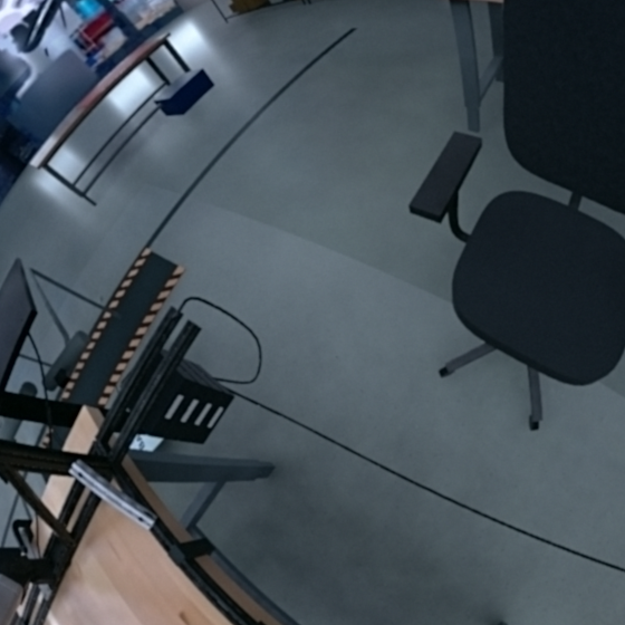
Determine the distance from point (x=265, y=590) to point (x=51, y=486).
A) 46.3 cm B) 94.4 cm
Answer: B
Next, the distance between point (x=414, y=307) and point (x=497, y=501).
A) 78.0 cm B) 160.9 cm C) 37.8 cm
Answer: A
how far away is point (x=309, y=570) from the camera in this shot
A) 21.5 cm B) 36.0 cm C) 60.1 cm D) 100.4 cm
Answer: D
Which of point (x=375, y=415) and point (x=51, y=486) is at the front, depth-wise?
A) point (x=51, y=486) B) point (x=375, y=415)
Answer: A
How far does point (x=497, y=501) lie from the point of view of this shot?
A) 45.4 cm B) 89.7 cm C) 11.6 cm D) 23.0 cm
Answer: B
